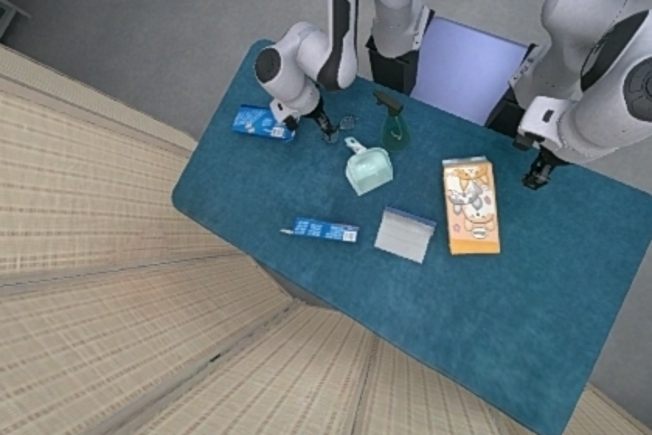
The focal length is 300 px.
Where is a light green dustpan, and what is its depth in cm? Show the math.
Position in the image: (373, 168)
Edges: (346, 167), (391, 165)
Size in the image = √((391 − 346)² + (167 − 165)²) = 45 px
Physical size ≈ 15.0 cm
Distance from the camera = focal length × physical size / size in the image = 300 × 15.0 / 45 = 100.0 cm
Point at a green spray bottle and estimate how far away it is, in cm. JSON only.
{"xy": [401, 140], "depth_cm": 89.8}
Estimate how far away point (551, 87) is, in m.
0.829
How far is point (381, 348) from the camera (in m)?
1.217
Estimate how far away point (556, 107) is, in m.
0.477
